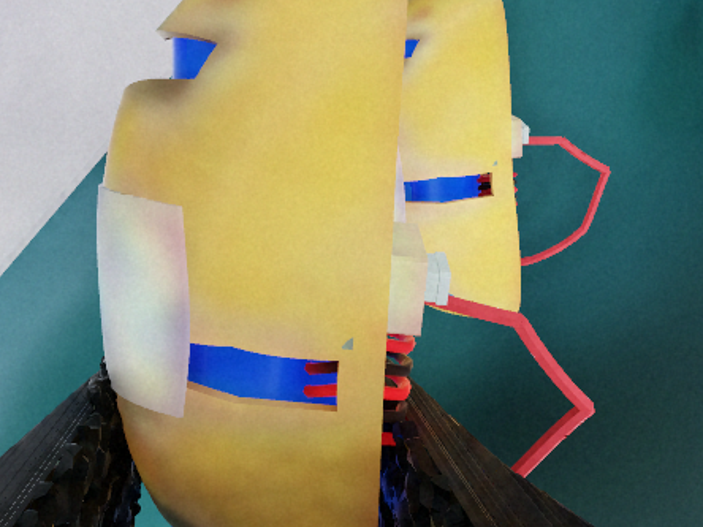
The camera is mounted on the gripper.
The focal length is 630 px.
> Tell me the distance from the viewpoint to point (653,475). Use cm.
about 25.4 centimetres
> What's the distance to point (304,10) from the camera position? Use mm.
about 59 millimetres
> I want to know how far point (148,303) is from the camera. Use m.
about 0.071 metres
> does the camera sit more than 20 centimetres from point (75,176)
no
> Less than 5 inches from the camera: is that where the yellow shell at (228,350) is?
yes
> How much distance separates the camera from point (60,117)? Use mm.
about 140 millimetres
